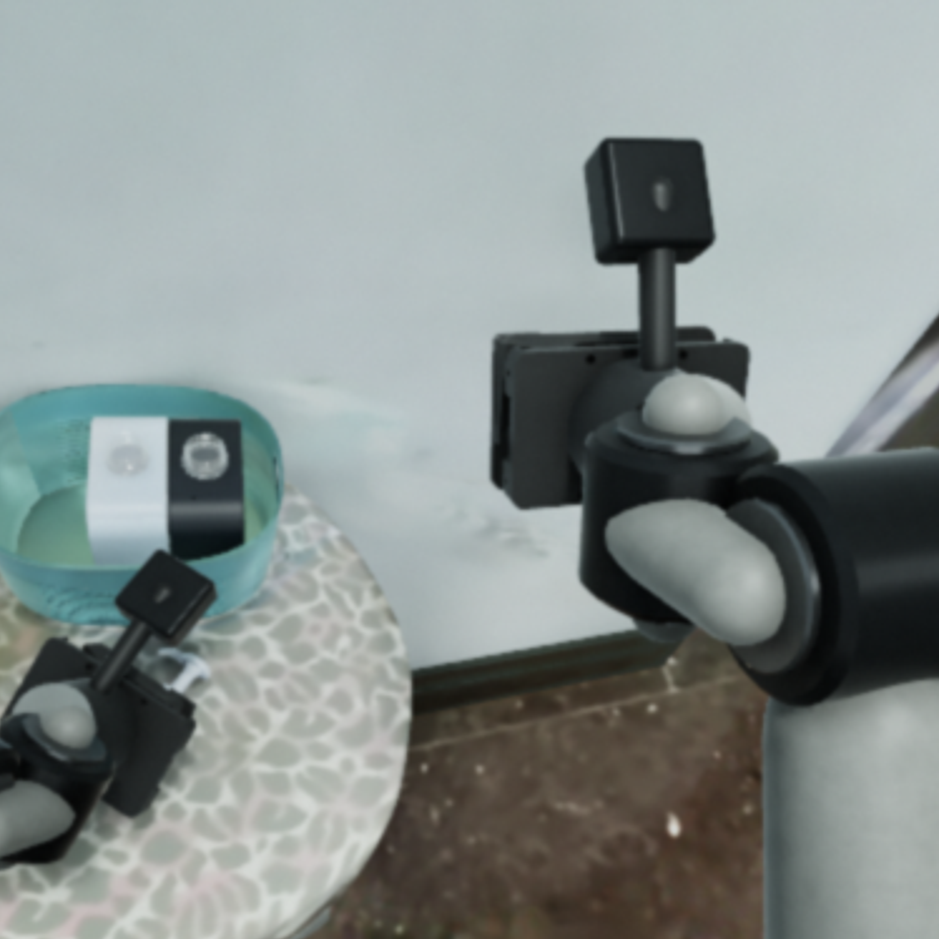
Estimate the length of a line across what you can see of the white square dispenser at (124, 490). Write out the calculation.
Real size ≈ 5.0 cm
Endpoints: (87, 491), (167, 489)
Apparent size = sqrt((167 - 87)^2 + (491 - 489)^2) = 80 px
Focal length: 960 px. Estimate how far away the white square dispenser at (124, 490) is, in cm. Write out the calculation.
Depth = focal length * real size / apparent size = 960 * 5.0 / 80 = 60.0 cm
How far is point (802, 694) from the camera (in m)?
0.24
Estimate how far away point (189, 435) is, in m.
0.68
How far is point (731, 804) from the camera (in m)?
1.42
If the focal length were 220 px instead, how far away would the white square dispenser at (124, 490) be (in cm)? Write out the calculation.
Depth = focal length * real size / apparent size = 220 * 5.0 / 80 = 13.8 cm
